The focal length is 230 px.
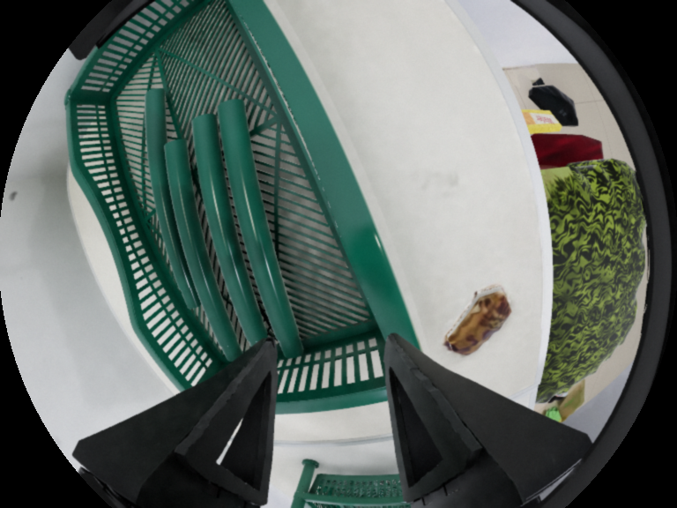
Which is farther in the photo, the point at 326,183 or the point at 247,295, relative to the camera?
the point at 247,295

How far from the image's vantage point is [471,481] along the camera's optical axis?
0.02 metres

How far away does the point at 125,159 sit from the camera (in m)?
0.17

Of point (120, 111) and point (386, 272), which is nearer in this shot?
point (386, 272)

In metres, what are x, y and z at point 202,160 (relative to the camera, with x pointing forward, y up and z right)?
(0.137, 0.066, -0.096)

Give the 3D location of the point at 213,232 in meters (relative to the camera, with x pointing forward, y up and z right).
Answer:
(0.154, 0.016, -0.091)

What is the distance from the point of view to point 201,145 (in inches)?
5.27

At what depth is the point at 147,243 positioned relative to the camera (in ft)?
0.62

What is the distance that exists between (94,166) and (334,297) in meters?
0.28

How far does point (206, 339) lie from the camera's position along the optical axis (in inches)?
8.75

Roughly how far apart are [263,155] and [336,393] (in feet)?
0.58

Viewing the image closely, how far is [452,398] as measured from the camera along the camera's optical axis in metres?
0.04

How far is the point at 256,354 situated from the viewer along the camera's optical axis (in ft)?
0.23

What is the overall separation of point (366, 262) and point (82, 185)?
0.28m

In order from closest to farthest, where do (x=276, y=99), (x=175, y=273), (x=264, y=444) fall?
(x=264, y=444) < (x=276, y=99) < (x=175, y=273)

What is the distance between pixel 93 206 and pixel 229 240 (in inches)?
6.83

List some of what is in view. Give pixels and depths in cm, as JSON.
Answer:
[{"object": "green pole", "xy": [209, 144], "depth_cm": 13.6}, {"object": "green basket", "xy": [271, 67], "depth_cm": 9.8}]

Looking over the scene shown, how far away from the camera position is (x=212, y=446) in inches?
1.27
